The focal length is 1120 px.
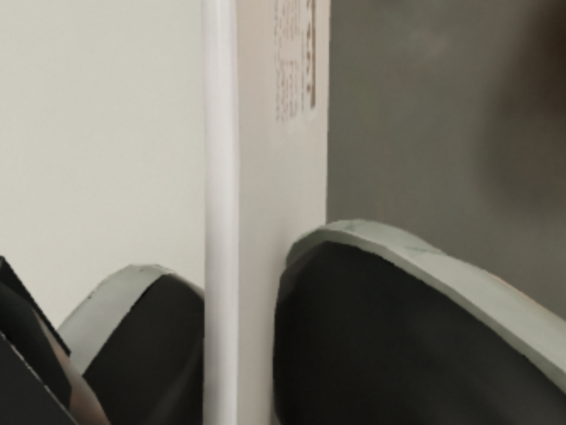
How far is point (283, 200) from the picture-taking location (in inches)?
4.89

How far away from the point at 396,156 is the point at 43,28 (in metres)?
0.152

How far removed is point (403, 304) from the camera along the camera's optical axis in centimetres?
11.0

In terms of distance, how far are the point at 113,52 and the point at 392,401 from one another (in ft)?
0.314

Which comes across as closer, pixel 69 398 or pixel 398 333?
pixel 69 398

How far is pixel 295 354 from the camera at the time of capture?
11.4 cm

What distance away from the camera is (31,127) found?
0.615 feet

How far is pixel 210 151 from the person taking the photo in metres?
0.088

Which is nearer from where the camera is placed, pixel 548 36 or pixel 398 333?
pixel 398 333

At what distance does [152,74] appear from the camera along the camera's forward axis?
0.592ft

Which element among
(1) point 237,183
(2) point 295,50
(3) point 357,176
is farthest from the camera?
(3) point 357,176

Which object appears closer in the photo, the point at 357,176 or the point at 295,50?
the point at 295,50

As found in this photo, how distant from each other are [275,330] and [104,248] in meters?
0.076

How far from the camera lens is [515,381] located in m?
0.104

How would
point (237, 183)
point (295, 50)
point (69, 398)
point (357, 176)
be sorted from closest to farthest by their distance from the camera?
point (69, 398) → point (237, 183) → point (295, 50) → point (357, 176)

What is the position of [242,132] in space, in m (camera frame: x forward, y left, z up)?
(0.095, 0.003, 0.007)

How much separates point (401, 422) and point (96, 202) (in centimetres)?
9.4

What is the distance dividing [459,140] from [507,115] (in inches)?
0.62

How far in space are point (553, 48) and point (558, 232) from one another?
0.054 m

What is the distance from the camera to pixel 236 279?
9.1cm

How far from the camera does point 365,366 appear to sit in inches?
4.25

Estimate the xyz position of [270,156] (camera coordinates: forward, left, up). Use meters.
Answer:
(0.112, 0.001, 0.006)

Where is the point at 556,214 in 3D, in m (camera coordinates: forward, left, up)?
(0.316, -0.076, 0.000)
